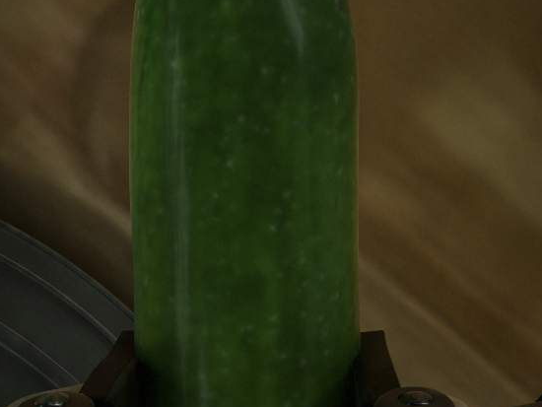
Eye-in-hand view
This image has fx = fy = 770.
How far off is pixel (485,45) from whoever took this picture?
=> 21.0 centimetres.
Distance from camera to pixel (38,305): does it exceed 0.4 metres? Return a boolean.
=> False
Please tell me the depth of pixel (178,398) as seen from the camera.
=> 13.3 centimetres.
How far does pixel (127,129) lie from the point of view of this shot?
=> 21.6 centimetres.
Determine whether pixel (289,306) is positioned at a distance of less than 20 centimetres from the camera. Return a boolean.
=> True
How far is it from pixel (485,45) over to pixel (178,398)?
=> 13.2 centimetres.
